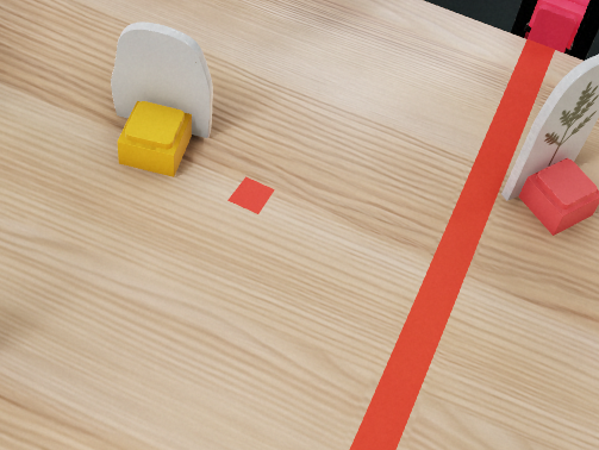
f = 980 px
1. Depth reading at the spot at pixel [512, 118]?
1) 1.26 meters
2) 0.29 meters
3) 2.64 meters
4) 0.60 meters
4
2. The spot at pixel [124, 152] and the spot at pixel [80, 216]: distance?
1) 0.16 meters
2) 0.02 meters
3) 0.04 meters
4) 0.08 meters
3
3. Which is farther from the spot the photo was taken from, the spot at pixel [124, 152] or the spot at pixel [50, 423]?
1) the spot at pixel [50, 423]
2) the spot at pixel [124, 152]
2
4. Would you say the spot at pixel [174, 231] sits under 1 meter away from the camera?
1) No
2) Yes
2
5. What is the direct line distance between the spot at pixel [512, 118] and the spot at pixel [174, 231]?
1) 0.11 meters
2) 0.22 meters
2
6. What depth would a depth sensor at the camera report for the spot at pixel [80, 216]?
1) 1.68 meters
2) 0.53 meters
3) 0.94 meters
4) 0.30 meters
2
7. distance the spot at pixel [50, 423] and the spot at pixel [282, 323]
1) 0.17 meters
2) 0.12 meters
2
